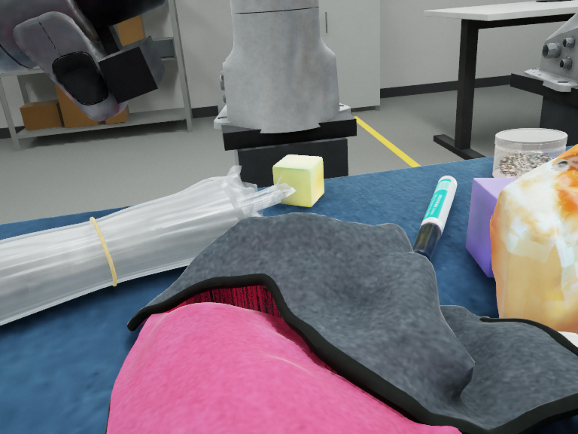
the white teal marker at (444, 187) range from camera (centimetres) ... 43
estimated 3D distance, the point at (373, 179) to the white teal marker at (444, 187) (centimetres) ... 9
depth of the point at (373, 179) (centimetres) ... 51
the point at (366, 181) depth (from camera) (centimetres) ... 51
